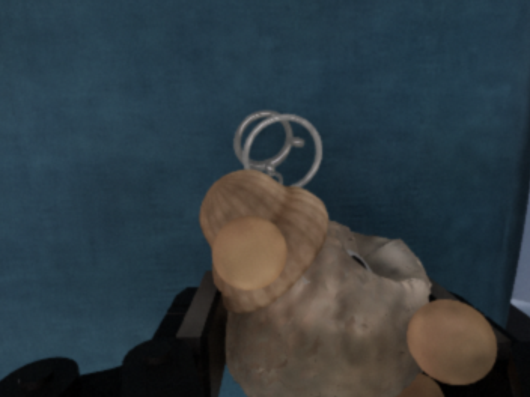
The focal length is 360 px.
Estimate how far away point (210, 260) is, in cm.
19.0
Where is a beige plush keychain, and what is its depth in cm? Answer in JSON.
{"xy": [312, 306], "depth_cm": 8.1}
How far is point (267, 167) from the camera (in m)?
0.130
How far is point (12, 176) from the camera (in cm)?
17.8
